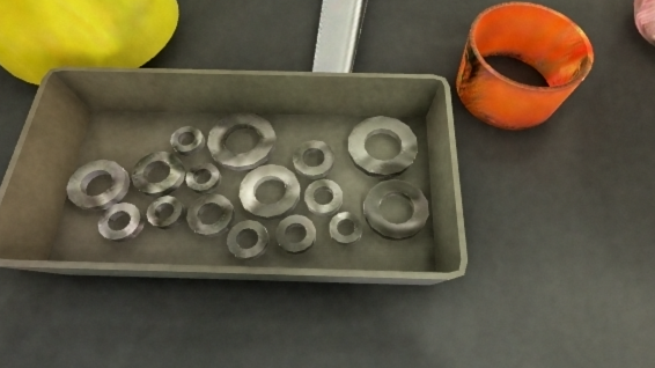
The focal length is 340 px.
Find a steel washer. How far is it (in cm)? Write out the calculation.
Pixel: (281, 226)
Edge pixels: (275, 234), (315, 234)
Size in the image = 315 - 275 = 40 px
Physical size ≈ 1.4 cm
Distance = focal length × physical size / size in the image = 340 × 1.4 / 40 = 11.9 cm
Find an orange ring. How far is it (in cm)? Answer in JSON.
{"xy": [509, 32], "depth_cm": 16.1}
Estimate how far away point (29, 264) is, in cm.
9.6
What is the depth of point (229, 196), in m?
0.127
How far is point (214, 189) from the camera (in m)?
0.126
